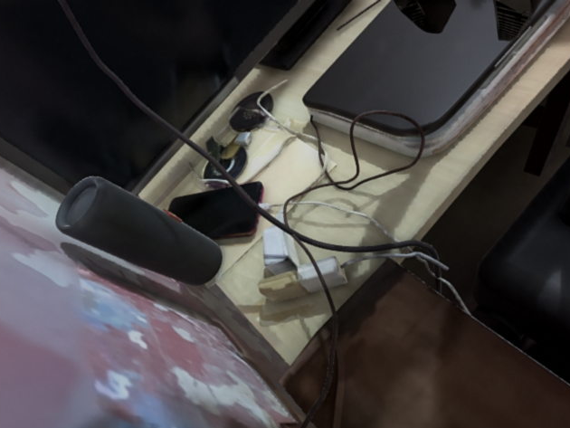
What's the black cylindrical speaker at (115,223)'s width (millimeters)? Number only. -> 64
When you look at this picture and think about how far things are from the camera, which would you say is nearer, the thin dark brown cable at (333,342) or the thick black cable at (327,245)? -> thin dark brown cable
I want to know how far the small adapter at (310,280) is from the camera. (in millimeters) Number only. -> 311
